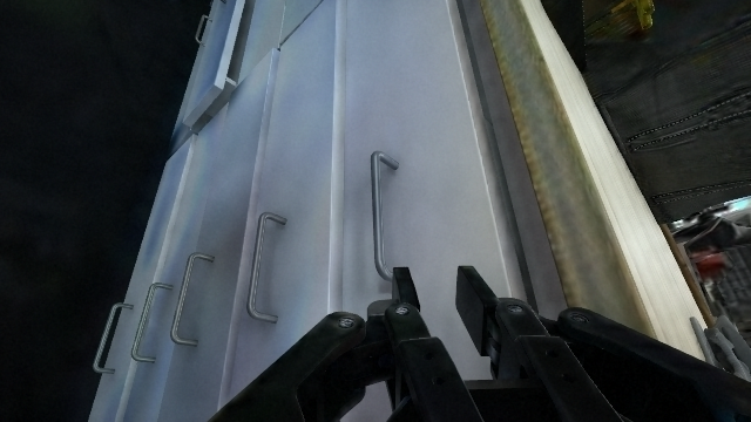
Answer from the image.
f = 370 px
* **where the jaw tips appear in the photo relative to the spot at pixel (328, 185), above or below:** below
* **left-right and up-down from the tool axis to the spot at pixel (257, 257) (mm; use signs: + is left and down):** (127, 51)
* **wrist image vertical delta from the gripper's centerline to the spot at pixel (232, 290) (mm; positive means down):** 107
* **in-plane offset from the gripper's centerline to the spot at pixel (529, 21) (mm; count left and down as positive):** (-85, -138)
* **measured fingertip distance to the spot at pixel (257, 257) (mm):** 215
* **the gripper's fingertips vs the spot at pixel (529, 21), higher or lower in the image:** lower
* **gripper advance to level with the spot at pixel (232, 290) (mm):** 213
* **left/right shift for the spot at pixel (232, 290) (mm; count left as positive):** 170
